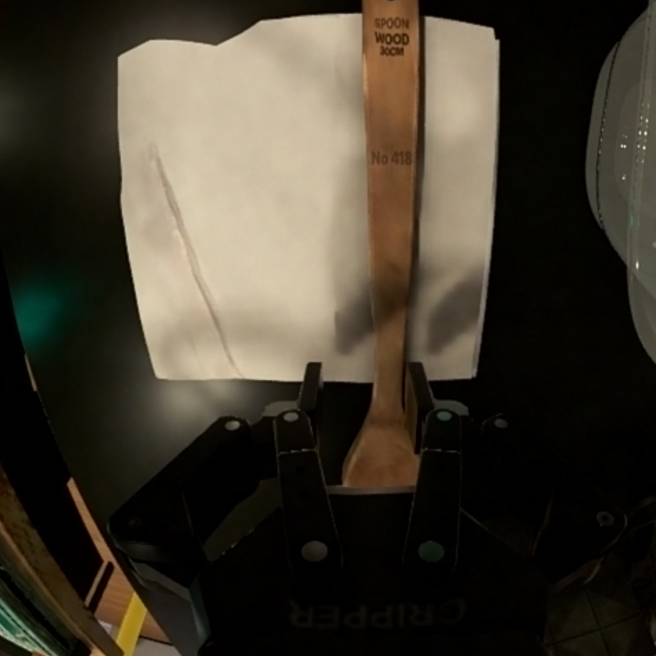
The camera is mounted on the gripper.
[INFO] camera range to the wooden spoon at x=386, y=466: 21 cm
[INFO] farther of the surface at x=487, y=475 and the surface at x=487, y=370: the surface at x=487, y=370
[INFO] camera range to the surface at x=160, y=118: 15 cm
